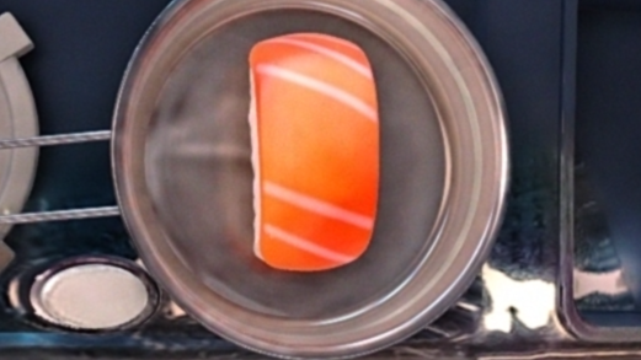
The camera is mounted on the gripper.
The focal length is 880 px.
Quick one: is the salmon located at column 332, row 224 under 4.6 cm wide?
Yep.

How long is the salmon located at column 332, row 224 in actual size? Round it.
6 cm.

